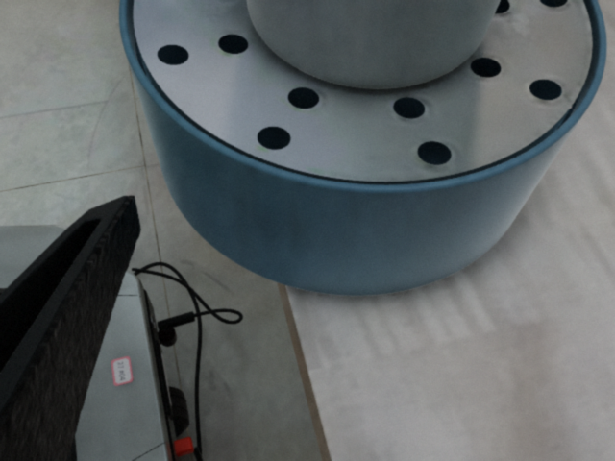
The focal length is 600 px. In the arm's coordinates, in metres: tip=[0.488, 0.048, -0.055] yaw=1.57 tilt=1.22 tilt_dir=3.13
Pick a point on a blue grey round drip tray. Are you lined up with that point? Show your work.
Blue grey round drip tray: pixel (395, 223)
Where the gripper would land, going straight down: (356, 318)
Gap right in the picture ~ 0.004 m
Gap up in the picture ~ 0.005 m
Picture right, in the arm's axes = (cos(yaw), sin(yaw)) = (cos(1.57), sin(1.57)) = (0.001, 1.000)
Picture up, in the arm's axes = (-sin(yaw), cos(yaw)) = (-1.000, 0.001)
Move = gap right * picture right + gap up * picture up = 0.004 * (0.001, 1.000) + 0.005 * (-1.000, 0.001) = (-0.005, 0.004) m
Goal = tip + move = (0.488, 0.048) + (-0.005, 0.004) = (0.483, 0.052) m
Distance to move = sqrt((-0.005)**2 + 0.004**2) = 0.006 m
Lined up (within 0.02 m)? 0.006 < 0.02, so yes
